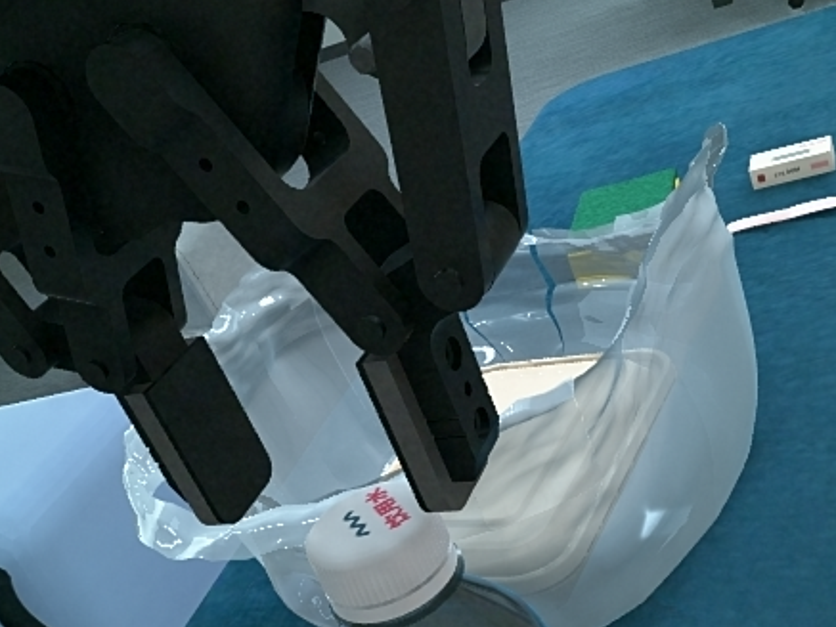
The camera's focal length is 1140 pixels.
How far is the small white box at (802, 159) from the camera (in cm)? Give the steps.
True size ≈ 5.7 cm
Edge pixels: (750, 173), (834, 152)
Size in the image = √((834 − 750)² + (173 − 152)²) = 87 px
Distance from the camera = focal length × true size / size in the image = 1140 × 5.7 / 87 = 74.7 cm
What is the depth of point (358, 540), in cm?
24.5
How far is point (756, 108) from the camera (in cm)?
95.9
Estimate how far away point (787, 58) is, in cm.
104.9
